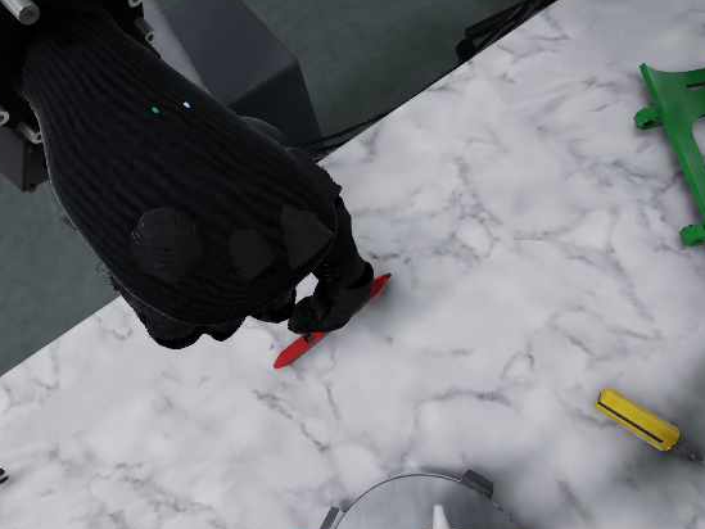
Query: How far is the red spike near x=297, y=349 to the spot at x=346, y=18 (inches)? Round it. Leave out the unit.
Result: 62
Query: Tell me how far into the scene the red spike near x=297, y=349 sits, measured from the camera. [inches] Round it. Leave out the unit.
Result: 13
Query: Tell me the distance between the spot at x=221, y=334 and the spot at x=502, y=125. [inches] Round it. Leave out the unit.
Result: 13
Query: Work out whether the spot at x=346, y=18 or the spot at x=597, y=66 is the more distant one.
Result: spot at x=346, y=18
Query: Which is further off, the spot at x=460, y=167 or the spot at x=221, y=334?
Result: spot at x=460, y=167
